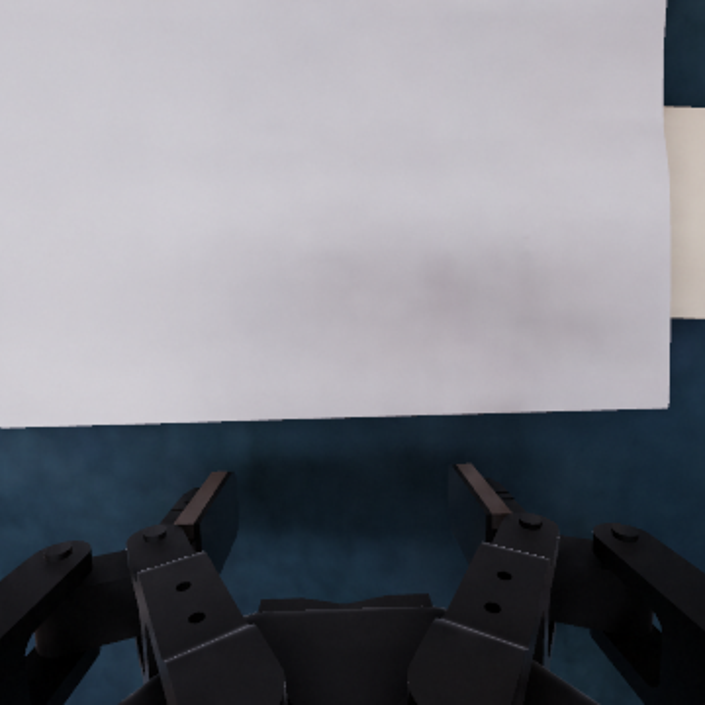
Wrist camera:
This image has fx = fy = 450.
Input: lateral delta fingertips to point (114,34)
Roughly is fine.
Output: Left: 7 centimetres.
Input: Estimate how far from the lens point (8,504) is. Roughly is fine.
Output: 16 centimetres.
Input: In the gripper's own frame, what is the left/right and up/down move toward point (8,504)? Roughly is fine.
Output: Left: 12 centimetres and down: 1 centimetre.
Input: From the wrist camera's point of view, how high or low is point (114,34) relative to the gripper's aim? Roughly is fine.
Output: Up: 14 centimetres.
